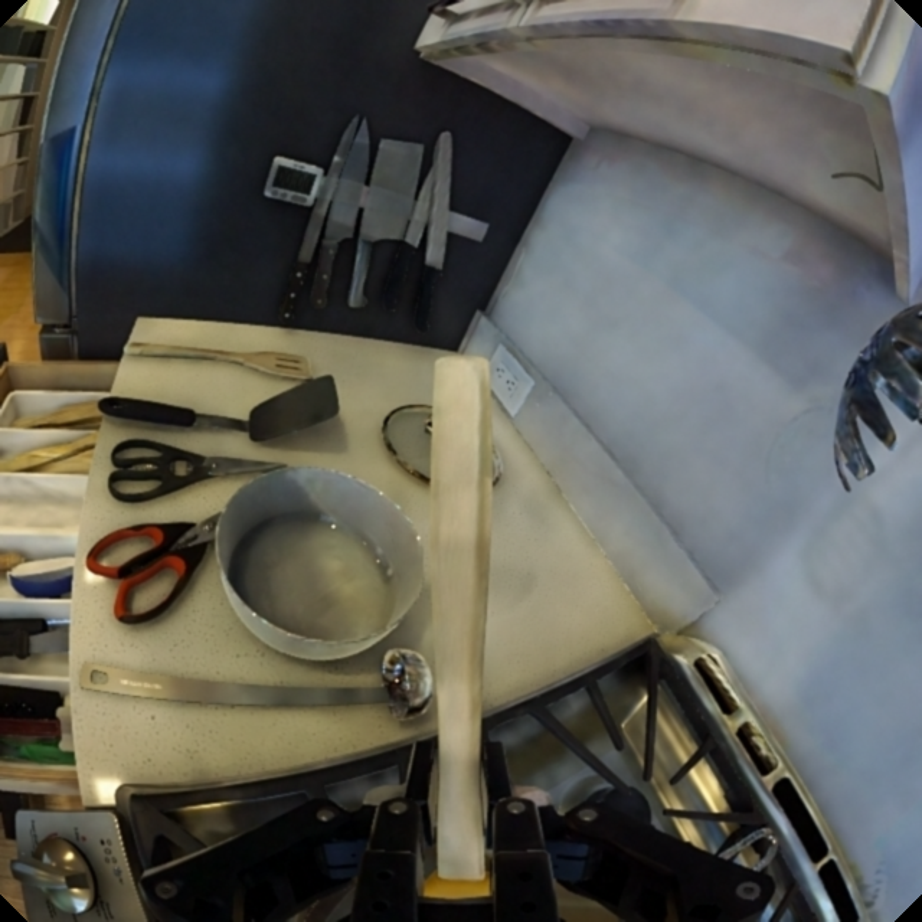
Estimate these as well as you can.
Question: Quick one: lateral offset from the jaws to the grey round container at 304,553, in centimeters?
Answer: left: 15

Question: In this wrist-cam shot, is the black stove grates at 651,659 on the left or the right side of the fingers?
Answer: right

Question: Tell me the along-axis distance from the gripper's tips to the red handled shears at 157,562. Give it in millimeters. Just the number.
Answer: 167

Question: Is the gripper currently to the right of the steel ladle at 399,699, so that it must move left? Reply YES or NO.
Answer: YES.

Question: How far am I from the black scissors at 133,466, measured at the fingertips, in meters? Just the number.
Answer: 0.42

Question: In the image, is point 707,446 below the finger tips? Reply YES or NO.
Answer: NO.

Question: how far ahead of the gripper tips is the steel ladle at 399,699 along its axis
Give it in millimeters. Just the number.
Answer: 200

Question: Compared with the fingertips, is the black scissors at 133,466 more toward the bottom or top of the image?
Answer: Top.

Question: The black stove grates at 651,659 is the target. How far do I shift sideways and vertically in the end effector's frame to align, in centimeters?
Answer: right: 21; down: 8

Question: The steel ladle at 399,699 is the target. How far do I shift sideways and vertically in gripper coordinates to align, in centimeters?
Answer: left: 5; down: 7

